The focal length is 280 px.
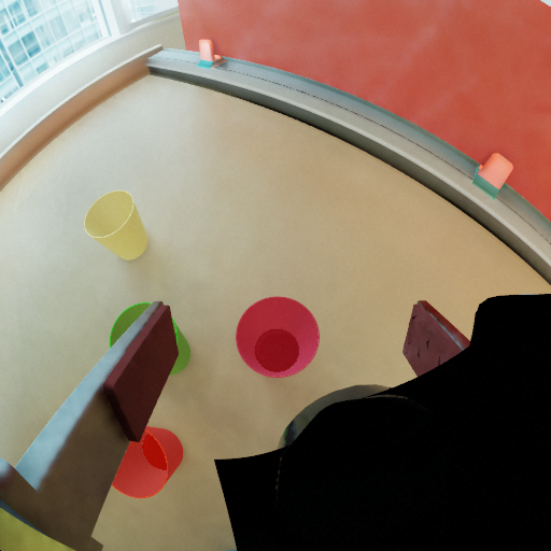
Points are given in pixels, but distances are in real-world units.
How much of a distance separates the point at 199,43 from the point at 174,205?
45.9cm

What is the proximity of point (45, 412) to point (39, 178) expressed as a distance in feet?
1.69

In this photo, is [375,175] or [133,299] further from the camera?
[375,175]

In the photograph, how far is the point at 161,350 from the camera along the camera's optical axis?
0.08 meters

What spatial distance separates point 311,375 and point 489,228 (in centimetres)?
42.7

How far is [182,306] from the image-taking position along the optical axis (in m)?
0.35

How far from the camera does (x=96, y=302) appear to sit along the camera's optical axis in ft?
1.14

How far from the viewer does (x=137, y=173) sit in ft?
1.48

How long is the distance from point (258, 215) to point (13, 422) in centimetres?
51.7

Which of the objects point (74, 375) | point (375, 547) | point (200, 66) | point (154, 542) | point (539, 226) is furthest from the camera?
point (200, 66)

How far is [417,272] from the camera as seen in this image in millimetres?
368

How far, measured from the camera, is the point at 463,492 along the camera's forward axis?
0.045 feet

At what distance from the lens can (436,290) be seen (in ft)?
1.17

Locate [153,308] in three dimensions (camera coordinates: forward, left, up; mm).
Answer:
(87, 40, -11)

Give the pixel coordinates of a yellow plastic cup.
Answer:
(114, 234)

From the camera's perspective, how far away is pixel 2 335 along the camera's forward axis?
31.9 cm

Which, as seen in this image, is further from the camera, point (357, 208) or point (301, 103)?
point (301, 103)

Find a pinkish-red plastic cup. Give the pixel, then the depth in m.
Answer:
[262,343], 0.328 m

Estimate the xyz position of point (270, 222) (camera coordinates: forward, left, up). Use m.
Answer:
(0.401, 0.007, 0.076)
